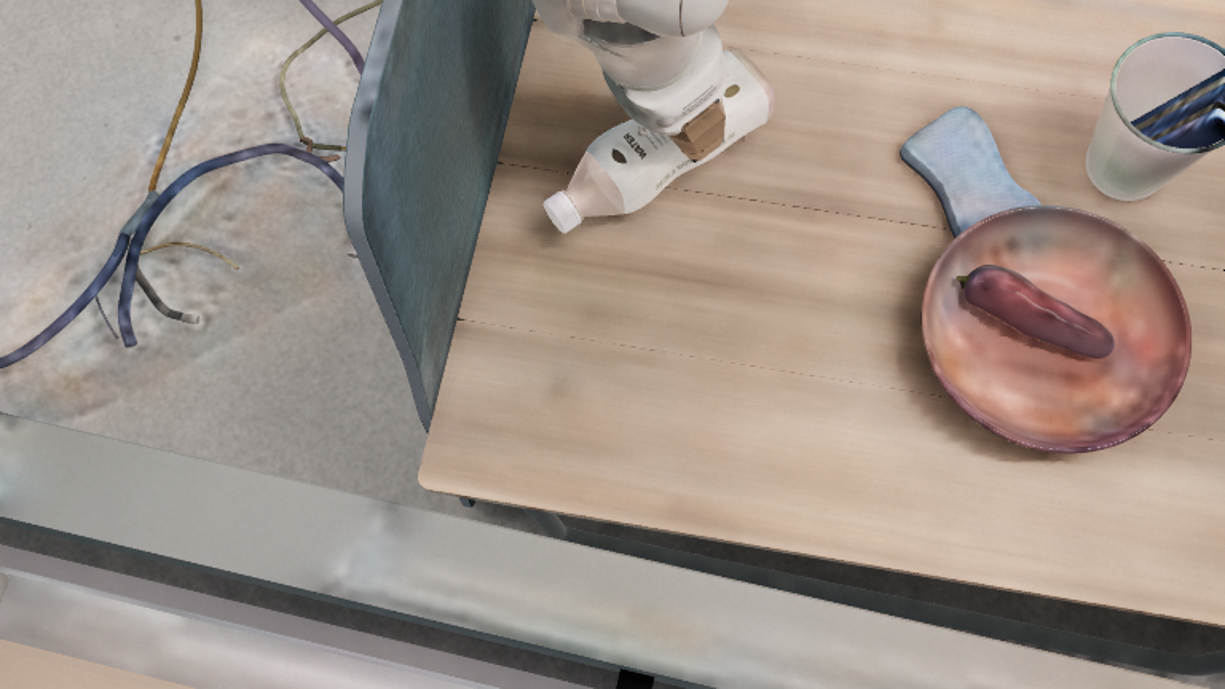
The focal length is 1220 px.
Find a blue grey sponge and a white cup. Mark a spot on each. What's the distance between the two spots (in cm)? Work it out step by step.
Blue grey sponge: pixel (973, 157), depth ≈ 103.7 cm
White cup: pixel (1150, 70), depth ≈ 98.0 cm
Difference in the image plane ≈ 14.0 cm
Depth difference = 103.7 - 98.0 = 5.7 cm
Straight-line distance = sqrt(difference in the image plane^2 + depth difference^2) = sqrt(14.0^2 + 5.7^2) = 15.1 cm
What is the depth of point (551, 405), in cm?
100.7
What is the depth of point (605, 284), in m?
1.038
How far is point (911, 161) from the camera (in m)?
1.047
